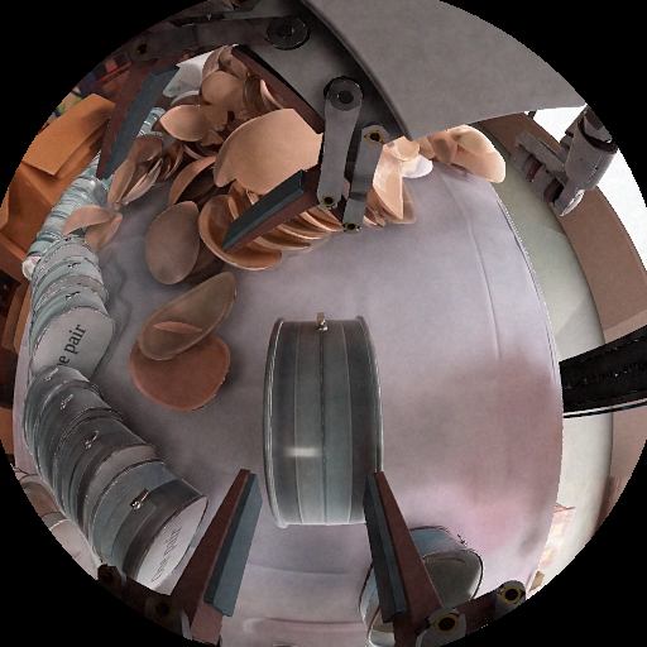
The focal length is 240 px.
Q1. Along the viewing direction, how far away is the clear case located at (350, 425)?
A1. 11.3 centimetres

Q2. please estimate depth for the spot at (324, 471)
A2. 10.6 centimetres

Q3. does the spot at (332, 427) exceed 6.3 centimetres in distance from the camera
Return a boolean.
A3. true

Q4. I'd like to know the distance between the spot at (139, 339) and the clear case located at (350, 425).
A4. 23.8 centimetres

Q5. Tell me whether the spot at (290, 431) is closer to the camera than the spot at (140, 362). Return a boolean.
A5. true

